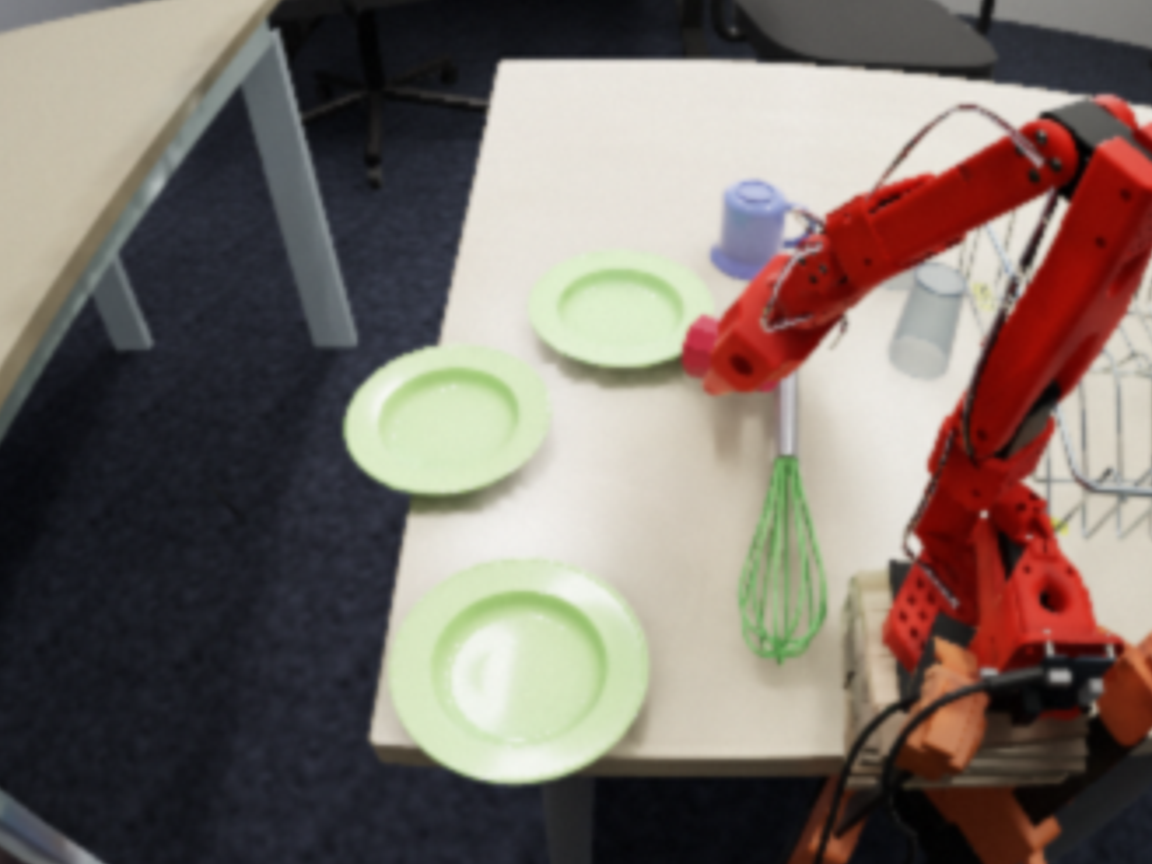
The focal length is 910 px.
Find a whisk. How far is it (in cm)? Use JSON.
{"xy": [789, 435], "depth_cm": 50.9}
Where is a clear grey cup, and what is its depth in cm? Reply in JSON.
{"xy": [922, 327], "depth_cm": 53.5}
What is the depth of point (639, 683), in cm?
42.4
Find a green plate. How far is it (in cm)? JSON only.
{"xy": [435, 411], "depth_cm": 57.5}
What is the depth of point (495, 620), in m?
0.470
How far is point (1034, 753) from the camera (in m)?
0.358
